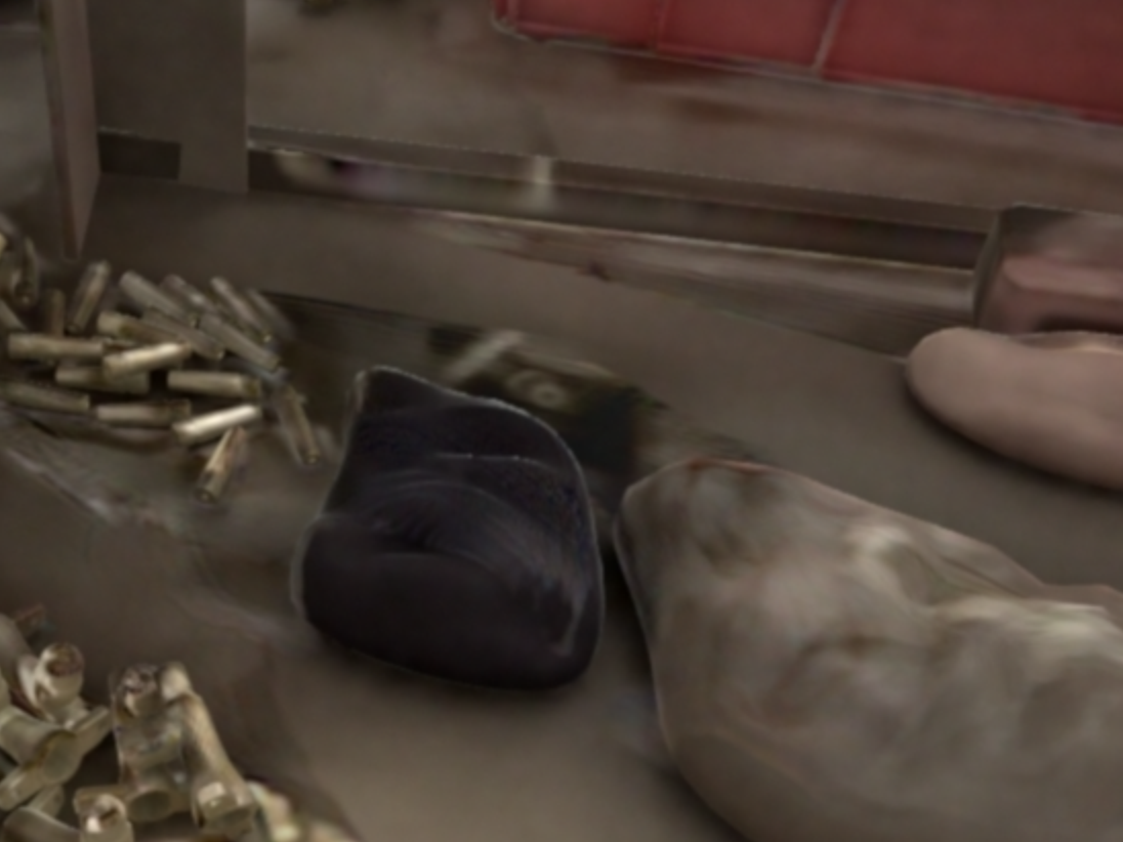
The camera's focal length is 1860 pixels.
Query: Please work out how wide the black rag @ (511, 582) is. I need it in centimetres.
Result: 7.5cm
